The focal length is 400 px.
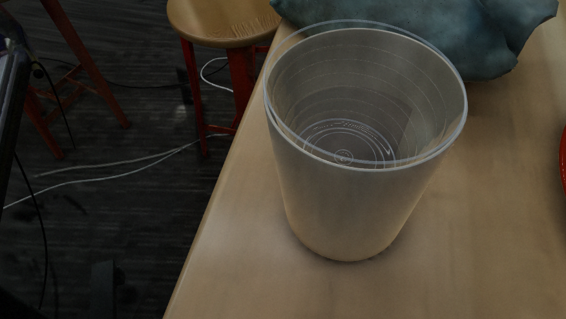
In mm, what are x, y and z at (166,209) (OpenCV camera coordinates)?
(-408, 173, 1412)

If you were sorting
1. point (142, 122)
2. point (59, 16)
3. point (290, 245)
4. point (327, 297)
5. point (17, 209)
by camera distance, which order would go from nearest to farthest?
1. point (327, 297)
2. point (290, 245)
3. point (59, 16)
4. point (17, 209)
5. point (142, 122)

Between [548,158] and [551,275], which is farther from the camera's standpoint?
[548,158]

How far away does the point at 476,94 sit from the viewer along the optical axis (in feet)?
1.165

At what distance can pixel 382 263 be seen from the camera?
0.875 ft

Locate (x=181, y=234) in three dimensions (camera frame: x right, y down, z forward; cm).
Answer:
(-34.1, 25.0, 135.5)

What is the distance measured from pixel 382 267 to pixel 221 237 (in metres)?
0.109

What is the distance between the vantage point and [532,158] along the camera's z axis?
1.026 feet

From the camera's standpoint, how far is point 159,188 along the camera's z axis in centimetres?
146.2

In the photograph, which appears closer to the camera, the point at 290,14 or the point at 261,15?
the point at 290,14

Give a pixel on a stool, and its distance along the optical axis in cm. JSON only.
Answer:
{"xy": [240, 1], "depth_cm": 100.6}

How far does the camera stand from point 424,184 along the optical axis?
199 mm

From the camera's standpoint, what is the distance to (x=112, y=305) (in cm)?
105.3

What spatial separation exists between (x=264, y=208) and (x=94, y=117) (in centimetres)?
159.4

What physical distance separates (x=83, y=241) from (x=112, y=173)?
27.0 centimetres

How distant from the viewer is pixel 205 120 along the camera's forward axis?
64.81 inches

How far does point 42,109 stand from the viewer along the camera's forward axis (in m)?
1.692

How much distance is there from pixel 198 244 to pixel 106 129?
1.516 meters
